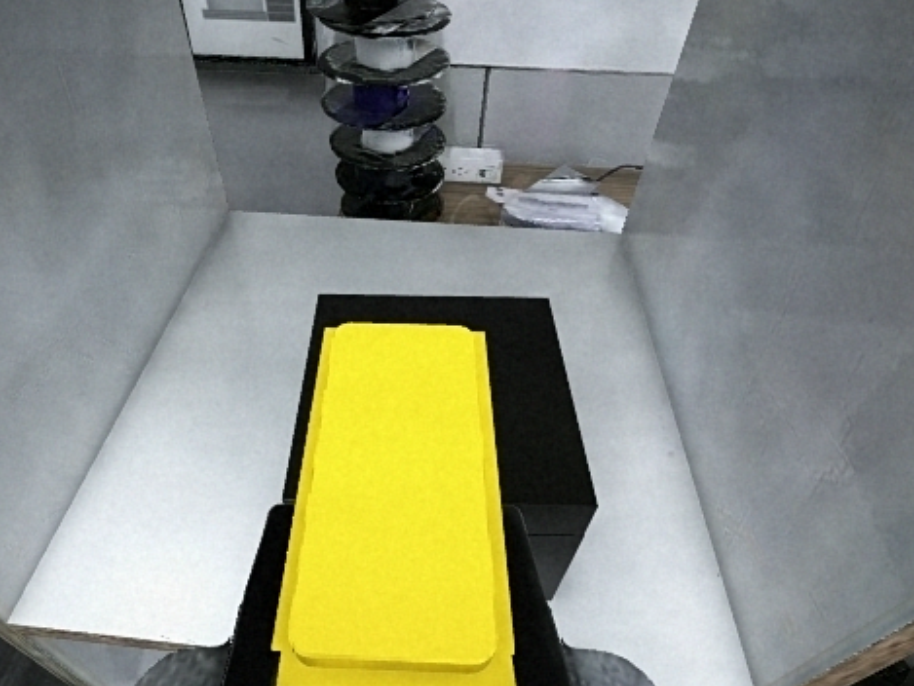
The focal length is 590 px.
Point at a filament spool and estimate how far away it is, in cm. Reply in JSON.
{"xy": [345, 98], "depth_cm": 97.9}
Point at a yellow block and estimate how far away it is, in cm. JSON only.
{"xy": [396, 478], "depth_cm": 8.9}
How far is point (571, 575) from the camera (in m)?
0.245
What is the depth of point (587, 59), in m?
1.084
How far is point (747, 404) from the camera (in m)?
0.234
